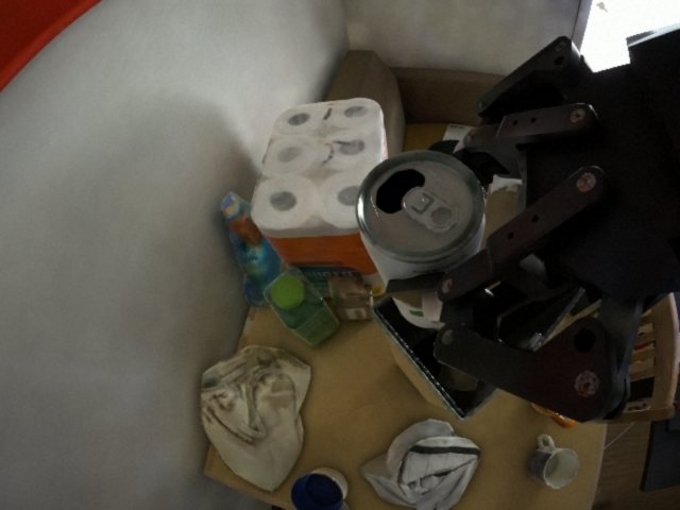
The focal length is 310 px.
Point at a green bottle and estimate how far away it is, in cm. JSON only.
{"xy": [321, 324], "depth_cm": 58.8}
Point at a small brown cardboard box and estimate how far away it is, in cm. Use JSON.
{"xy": [354, 291], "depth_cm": 57.0}
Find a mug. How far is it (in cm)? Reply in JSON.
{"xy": [549, 464], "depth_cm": 43.5}
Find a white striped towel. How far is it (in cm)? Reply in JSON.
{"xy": [409, 463], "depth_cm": 45.1}
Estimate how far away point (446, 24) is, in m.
1.007
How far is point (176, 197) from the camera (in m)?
0.475
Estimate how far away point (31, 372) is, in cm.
22.8
